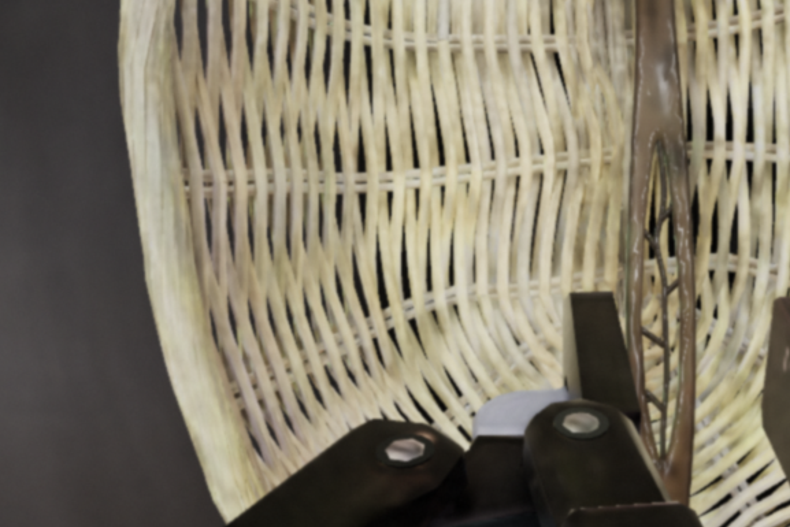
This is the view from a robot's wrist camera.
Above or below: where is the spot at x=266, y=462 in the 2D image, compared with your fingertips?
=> below
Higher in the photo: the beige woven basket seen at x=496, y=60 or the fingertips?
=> the beige woven basket seen at x=496, y=60
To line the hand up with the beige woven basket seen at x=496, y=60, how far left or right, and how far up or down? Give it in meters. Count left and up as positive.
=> +0.028, +0.029
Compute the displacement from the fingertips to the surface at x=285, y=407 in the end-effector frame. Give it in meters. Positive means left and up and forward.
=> +0.062, -0.017, +0.016
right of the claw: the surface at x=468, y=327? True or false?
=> false
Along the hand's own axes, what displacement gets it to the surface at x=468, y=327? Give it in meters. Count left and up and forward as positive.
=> +0.033, -0.020, +0.055
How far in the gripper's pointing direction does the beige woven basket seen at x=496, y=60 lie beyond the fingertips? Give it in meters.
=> 0.071
